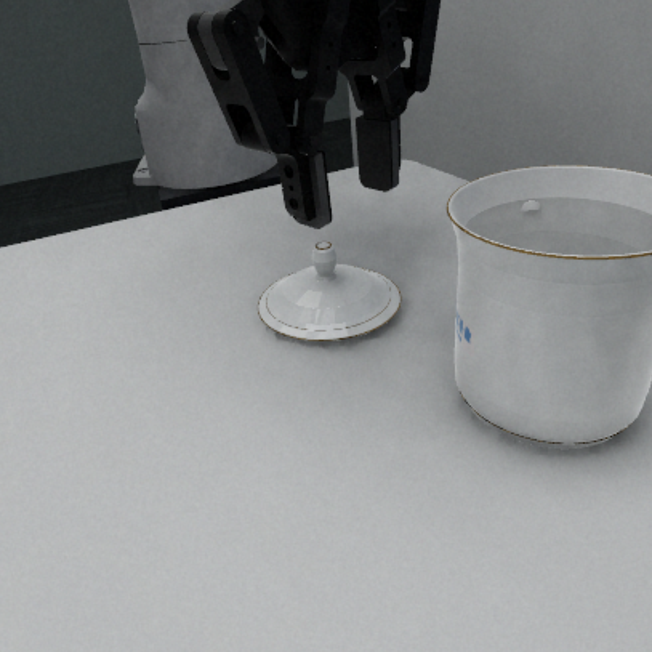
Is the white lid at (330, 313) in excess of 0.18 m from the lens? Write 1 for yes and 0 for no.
1
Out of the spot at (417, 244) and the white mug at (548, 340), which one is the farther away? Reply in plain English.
The spot at (417, 244) is further.
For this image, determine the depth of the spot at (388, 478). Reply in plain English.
Depth: 0.250 m.
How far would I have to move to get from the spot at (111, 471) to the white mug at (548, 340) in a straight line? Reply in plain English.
They're about 0.196 m apart.
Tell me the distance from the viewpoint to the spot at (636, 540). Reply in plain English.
It's about 0.222 m away.
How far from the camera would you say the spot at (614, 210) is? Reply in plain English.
Roughly 0.262 m.
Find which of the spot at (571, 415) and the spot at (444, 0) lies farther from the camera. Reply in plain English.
That would be the spot at (444, 0).
